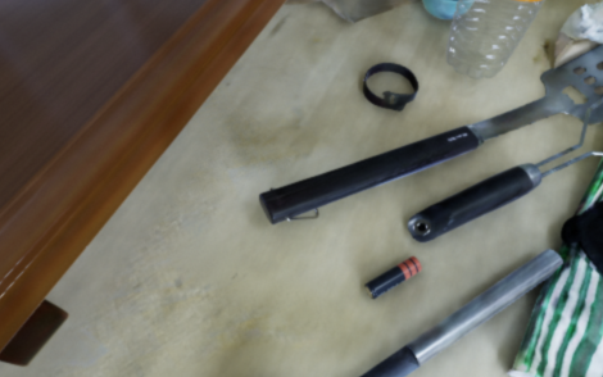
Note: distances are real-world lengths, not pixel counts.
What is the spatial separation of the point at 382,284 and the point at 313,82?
0.803 ft

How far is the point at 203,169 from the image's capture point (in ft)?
1.279

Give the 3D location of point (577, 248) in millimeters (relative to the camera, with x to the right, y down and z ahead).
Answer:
(241, 52, 316)

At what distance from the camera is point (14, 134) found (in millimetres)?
207

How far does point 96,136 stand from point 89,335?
17.8 cm

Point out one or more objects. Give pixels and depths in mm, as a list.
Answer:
- potato masher (472, 204): 328 mm
- plastic water bottle (499, 14): 371 mm
- green striped towel (571, 351): 261 mm
- slotted metal spatula (279, 204): 318 mm

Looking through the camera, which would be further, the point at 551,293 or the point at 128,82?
the point at 551,293

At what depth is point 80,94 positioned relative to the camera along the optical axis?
0.723ft

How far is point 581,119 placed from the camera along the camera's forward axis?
0.407 m

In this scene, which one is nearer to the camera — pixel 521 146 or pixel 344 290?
pixel 344 290

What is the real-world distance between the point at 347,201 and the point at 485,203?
0.122 meters

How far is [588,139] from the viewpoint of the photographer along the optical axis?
1.295 ft

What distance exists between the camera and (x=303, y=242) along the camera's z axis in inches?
13.52

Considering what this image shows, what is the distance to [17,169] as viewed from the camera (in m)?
0.195

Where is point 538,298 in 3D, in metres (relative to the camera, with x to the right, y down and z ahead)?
(0.194, 0.090, 0.297)

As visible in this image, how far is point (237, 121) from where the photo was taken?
422mm

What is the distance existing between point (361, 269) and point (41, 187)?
0.734ft

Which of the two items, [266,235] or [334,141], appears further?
[334,141]
